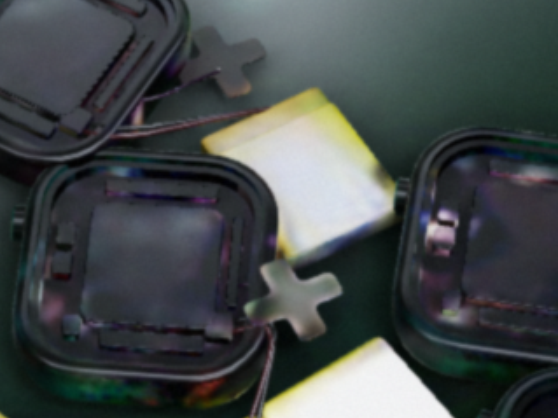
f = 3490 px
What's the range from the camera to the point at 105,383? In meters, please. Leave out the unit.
0.554

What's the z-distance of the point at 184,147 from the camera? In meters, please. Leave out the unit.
0.593

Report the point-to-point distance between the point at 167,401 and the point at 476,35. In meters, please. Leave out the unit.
0.096

